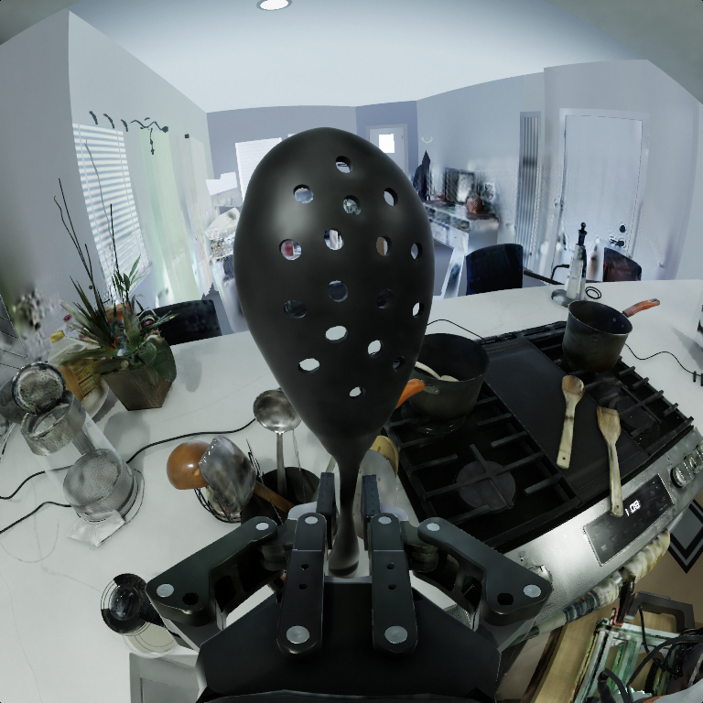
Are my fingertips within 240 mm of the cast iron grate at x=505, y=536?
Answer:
No.
